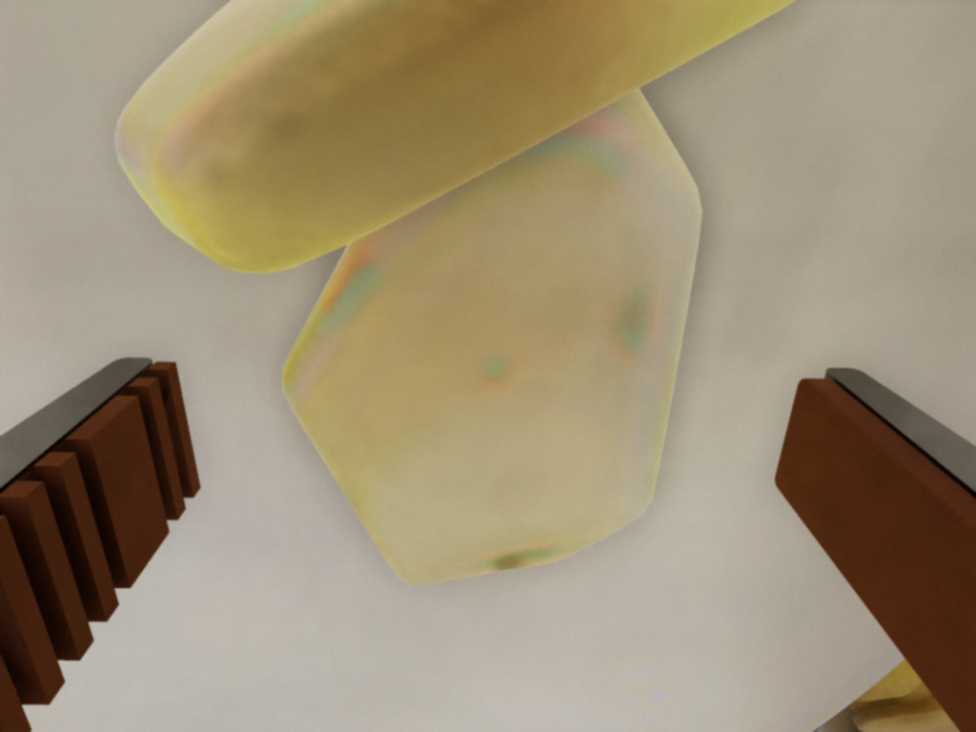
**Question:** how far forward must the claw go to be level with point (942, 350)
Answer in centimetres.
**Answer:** Around 2.3 cm

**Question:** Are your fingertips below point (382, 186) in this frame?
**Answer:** Yes

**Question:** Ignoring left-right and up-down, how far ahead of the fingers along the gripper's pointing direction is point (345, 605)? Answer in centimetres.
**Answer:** Around 2.3 cm

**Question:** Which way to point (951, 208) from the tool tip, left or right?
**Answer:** Right

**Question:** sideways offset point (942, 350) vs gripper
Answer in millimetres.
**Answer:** 67 mm to the right

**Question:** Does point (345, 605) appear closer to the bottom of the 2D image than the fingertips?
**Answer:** Yes

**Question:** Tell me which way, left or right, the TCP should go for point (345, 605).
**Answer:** Left

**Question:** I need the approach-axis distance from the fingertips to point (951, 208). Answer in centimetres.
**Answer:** Around 2.3 cm

